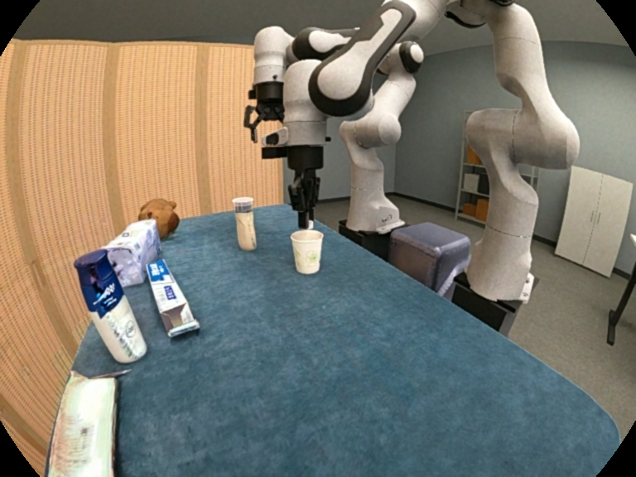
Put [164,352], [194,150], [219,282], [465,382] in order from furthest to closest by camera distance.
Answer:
[194,150] → [219,282] → [164,352] → [465,382]

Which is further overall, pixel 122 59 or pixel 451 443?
pixel 122 59

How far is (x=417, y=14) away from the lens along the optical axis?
0.945ft

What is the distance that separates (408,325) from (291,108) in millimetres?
446

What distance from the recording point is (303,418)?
0.239m

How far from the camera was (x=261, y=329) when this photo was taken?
1.286 feet

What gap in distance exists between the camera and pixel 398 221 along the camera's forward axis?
2.949 feet

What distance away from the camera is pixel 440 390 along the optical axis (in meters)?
0.259

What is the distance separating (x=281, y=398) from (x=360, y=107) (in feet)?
1.384

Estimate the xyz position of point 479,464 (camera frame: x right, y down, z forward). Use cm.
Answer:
(17.1, 23.8, 14.9)

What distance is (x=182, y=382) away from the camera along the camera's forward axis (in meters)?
0.272

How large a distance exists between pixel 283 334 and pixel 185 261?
0.408 meters

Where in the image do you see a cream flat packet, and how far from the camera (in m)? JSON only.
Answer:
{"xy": [98, 402], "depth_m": 0.186}

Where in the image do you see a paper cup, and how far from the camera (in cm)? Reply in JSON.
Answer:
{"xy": [305, 262], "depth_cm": 55.9}

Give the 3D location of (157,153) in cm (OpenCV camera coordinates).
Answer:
(-80.3, -42.5, 104.0)

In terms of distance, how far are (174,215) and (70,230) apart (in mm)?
591

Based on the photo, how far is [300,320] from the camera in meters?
0.417

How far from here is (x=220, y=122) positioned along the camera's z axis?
1213 millimetres

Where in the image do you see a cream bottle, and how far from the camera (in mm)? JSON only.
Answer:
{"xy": [244, 236], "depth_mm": 675}
